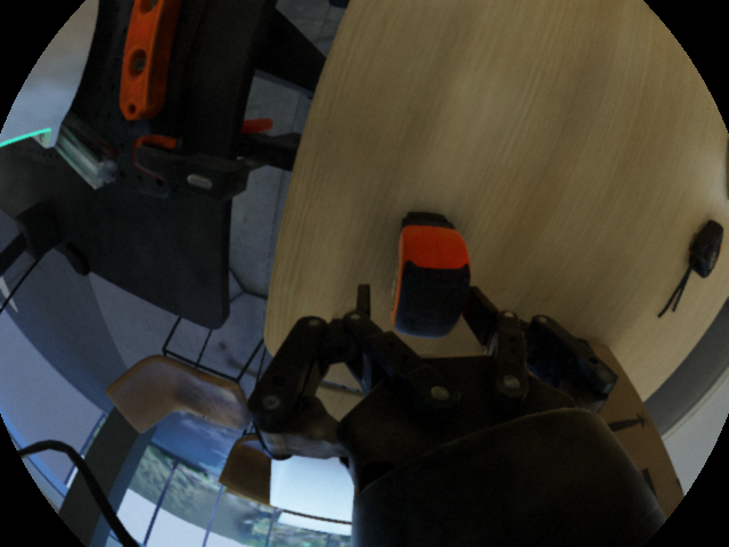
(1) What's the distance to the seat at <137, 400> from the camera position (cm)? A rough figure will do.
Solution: Its depth is about 75 cm.
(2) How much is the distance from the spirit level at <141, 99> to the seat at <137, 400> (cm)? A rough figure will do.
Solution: My estimate is 122 cm.
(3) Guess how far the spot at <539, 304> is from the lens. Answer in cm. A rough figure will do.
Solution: Its depth is about 24 cm.
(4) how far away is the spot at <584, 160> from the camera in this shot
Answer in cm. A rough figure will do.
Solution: The camera is 16 cm from the spot at <584, 160>.
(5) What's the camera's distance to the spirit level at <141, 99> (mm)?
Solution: I'd say 109 mm.
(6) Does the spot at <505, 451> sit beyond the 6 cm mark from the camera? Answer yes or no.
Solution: no
